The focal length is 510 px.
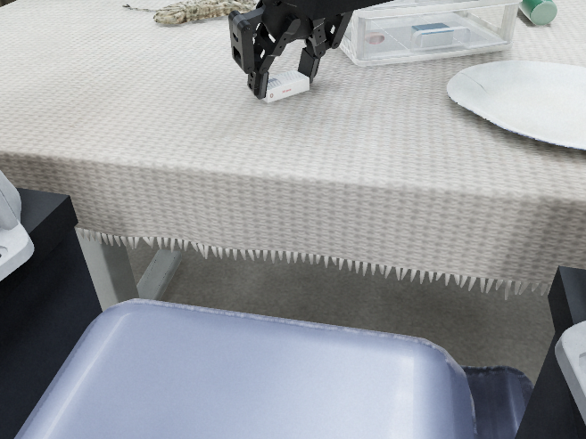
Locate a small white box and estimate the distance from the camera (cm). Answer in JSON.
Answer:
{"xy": [279, 85], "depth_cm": 53.2}

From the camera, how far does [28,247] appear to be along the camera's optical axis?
0.33 m

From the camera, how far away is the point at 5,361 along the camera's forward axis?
36.0cm

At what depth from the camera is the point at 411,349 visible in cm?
25.4

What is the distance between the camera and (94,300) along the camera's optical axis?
1.489 ft

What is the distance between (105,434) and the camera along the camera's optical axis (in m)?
0.22

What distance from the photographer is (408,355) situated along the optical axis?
0.821ft

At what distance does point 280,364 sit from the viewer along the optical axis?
0.812 ft

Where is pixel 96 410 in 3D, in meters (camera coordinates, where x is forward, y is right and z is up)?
(0.232, -0.087, -0.082)

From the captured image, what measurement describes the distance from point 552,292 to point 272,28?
1.049ft

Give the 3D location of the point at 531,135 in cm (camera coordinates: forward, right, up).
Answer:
(44.0, 20.8, 7.6)

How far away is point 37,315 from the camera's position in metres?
0.38
